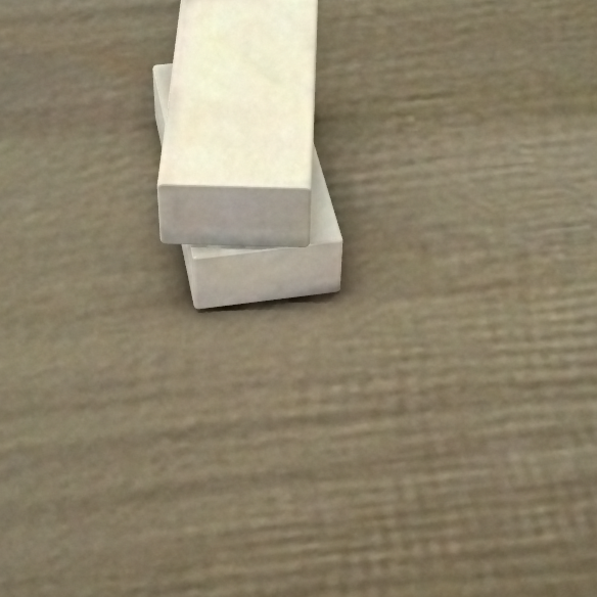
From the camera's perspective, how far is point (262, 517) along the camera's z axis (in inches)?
11.63

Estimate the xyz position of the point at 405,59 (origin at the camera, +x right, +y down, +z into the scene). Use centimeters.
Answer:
(2.5, -5.5, 38.7)

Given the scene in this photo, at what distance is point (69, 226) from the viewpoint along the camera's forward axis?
13.60 inches

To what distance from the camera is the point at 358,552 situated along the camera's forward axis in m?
0.291

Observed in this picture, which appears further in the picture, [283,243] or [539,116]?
[539,116]

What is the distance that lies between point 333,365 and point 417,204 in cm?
4.9

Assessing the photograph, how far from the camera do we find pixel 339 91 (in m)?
0.378

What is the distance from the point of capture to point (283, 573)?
0.943 ft

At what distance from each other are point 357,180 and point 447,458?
0.076 meters

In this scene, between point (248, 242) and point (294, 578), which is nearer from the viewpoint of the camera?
point (294, 578)

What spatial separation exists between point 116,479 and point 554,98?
142 millimetres

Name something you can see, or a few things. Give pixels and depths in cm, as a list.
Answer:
- wooden cuboid (213,269): 32.2 cm

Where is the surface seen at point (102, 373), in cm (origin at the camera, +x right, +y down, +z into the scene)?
(-3.7, 1.4, 31.8)

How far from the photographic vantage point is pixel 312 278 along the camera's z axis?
12.95 inches

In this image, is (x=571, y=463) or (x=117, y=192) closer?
(x=571, y=463)

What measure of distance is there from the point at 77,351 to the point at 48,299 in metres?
0.015

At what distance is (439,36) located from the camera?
0.393m

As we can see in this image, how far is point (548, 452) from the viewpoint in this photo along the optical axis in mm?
307
